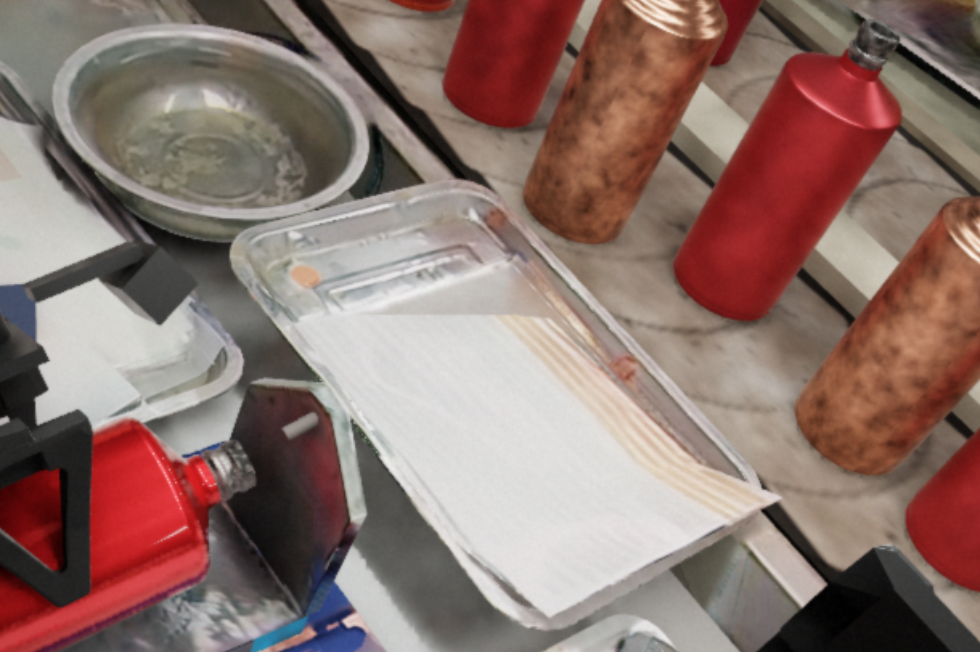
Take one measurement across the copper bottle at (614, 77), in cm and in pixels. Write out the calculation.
True size ≈ 7.7 cm
Opposite edges: (576, 58), (684, 112)
Size in the image = √((684 - 576)² + (112 - 58)²) = 121 px
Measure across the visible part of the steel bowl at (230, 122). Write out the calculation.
True size ≈ 20.5 cm
Opposite edges: (51, 93), (362, 171)
Size in the image = √((362 - 51)² + (171 - 93)²) = 321 px
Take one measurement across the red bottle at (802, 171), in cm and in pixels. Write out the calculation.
True size ≈ 7.8 cm
Opposite edges: (745, 131), (846, 201)
Size in the image = √((846 - 745)² + (201 - 131)²) = 123 px
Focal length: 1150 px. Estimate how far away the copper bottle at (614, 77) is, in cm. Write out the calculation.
Distance = focal length · true size / size in the image = 1150 · 7.7 / 121 = 73.2 cm
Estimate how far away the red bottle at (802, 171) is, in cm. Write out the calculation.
Distance = focal length · true size / size in the image = 1150 · 7.8 / 123 = 72.9 cm
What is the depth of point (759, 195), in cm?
73.7
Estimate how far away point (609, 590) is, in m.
0.60
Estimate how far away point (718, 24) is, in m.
0.71
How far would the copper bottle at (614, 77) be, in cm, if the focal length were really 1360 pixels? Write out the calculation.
Distance = focal length · true size / size in the image = 1360 · 7.7 / 121 = 86.5 cm
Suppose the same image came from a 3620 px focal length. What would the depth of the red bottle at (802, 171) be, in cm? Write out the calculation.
Distance = focal length · true size / size in the image = 3620 · 7.8 / 123 = 229.6 cm
